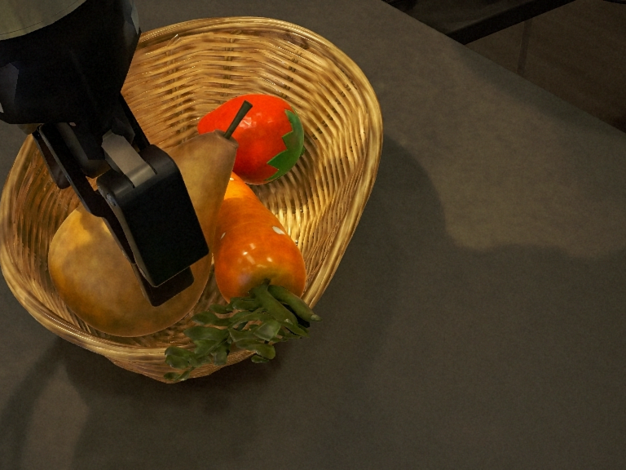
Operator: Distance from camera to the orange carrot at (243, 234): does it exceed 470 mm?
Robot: Yes.
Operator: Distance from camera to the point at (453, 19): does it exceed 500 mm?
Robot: Yes.
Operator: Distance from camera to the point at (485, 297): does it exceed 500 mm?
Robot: Yes.
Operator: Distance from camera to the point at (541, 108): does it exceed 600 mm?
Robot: Yes.
